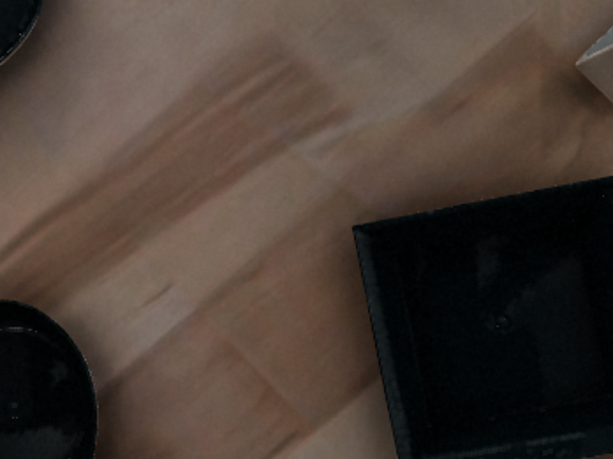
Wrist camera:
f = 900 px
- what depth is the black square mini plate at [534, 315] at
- Looks like 0.222 meters.
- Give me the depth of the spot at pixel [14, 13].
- Depth: 0.225 meters.
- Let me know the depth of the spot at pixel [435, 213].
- Somewhere near 0.209 meters.
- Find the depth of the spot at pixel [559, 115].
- 0.223 meters.
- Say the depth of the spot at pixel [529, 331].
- It's 0.222 meters away.
